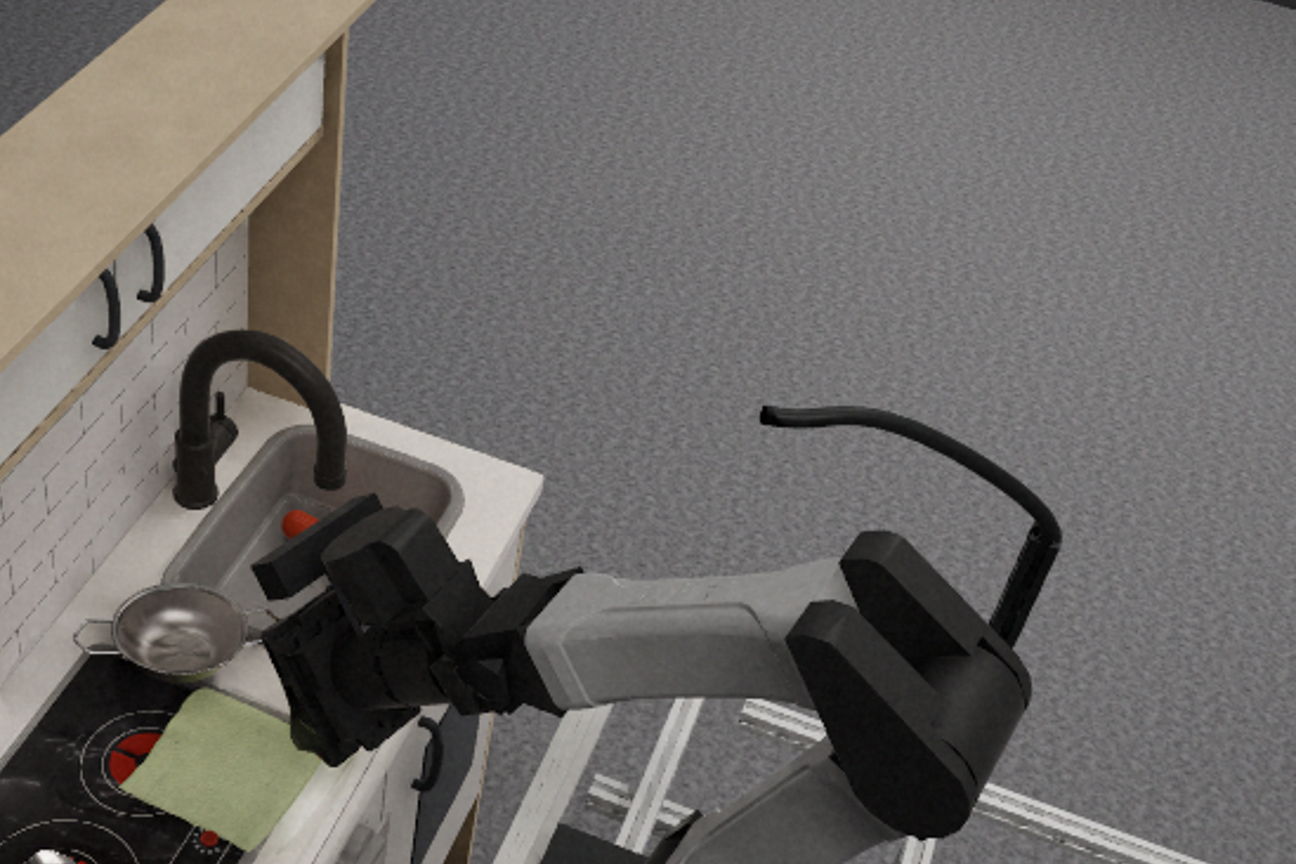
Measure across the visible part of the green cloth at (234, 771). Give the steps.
Real size ≈ 10.8 cm
Edge pixels: (163, 736), (294, 801)
Apparent size = sqrt((294 - 163)^2 + (801 - 736)^2) = 146 px
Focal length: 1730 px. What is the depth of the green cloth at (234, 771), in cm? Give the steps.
Distance from the camera = focal length * real size / apparent size = 1730 * 10.8 / 146 = 128.0 cm
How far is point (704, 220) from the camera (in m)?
2.947
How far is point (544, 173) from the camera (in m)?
2.993
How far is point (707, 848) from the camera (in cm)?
97.8
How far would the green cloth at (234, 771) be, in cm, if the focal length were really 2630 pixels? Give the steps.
Distance from the camera = focal length * real size / apparent size = 2630 * 10.8 / 146 = 194.5 cm
